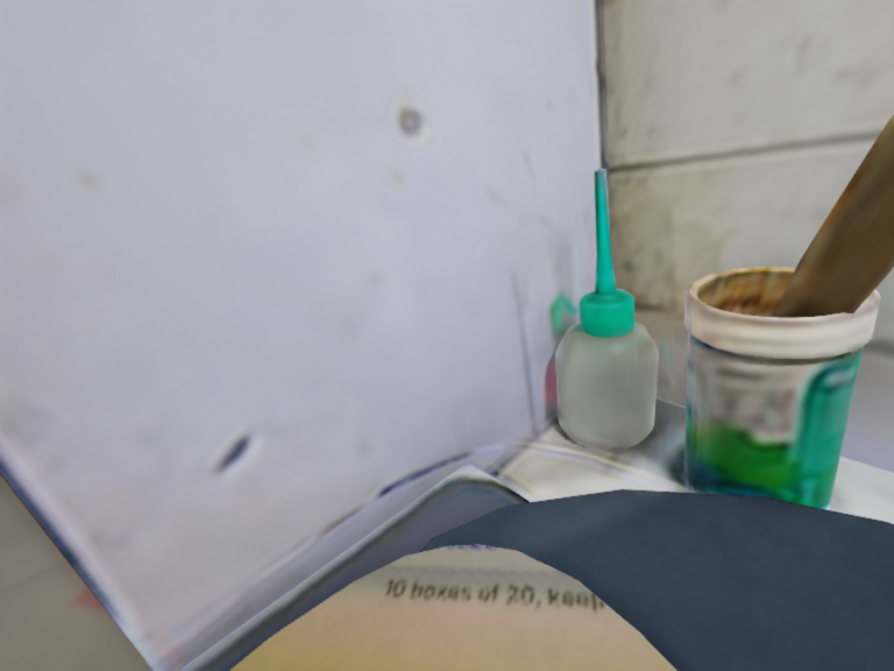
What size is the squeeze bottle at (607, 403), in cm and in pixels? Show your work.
True span: about 5.5 cm
Endpoints: (607, 337), (607, 449)
Span in pixels = 449 - 337 = 112 px
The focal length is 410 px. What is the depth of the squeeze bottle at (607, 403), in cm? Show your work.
Distance = focal length * true span / span in pixels = 410 * 5.5 / 112 = 20.1 cm
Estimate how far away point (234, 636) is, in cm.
13.2
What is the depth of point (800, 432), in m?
0.128
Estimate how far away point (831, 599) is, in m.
0.107
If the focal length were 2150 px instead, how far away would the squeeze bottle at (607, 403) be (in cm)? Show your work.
Distance = focal length * true span / span in pixels = 2150 * 5.5 / 112 = 105.6 cm
